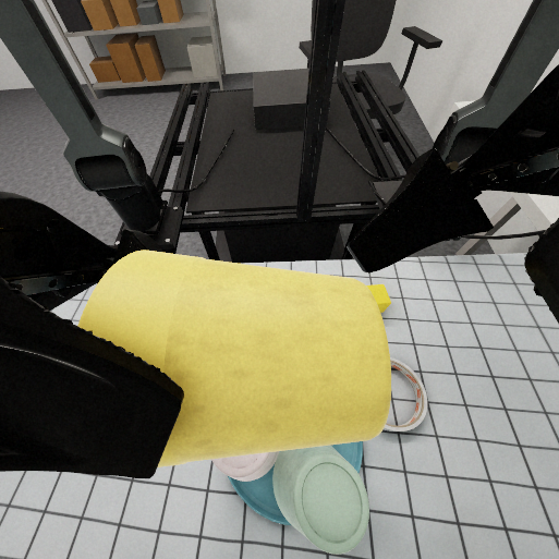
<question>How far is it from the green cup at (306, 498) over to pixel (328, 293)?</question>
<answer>190 mm</answer>
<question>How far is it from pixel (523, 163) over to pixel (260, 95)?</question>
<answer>844 mm</answer>
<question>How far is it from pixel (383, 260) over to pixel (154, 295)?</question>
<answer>124 mm</answer>
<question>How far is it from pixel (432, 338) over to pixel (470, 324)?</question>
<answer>69 mm</answer>
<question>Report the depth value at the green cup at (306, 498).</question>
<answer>186 mm</answer>
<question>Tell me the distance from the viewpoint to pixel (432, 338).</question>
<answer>399 mm</answer>
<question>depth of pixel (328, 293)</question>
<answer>77 mm</answer>
